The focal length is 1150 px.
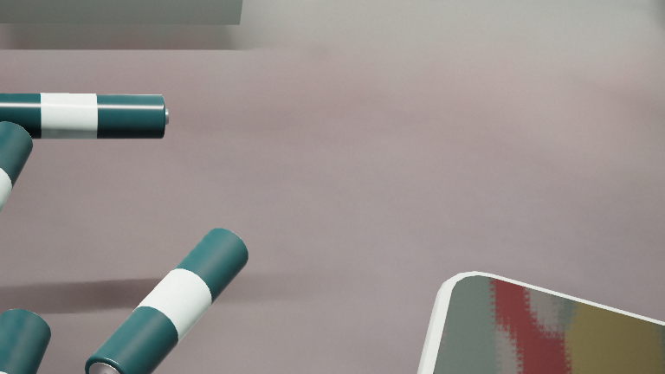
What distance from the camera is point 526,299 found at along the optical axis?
22.8 centimetres

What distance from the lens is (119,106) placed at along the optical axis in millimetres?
255

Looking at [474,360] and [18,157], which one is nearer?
[474,360]

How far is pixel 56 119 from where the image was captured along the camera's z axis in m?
0.251

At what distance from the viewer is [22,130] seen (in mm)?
244

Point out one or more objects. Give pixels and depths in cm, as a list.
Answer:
- battery (231, 255): 22.4 cm

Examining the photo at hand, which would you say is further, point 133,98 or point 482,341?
point 133,98

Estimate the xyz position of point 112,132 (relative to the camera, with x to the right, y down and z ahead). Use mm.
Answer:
(-49, -12, 256)

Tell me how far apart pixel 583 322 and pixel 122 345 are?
3.51 inches

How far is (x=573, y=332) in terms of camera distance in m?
0.223

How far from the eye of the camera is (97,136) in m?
0.256

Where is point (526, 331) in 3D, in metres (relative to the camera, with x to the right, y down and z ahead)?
(0.037, 0.028, 0.221)

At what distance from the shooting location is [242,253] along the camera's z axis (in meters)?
0.227

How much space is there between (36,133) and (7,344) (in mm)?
69

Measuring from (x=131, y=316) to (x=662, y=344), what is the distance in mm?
102

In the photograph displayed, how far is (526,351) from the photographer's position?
0.216m

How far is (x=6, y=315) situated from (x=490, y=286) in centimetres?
9.3
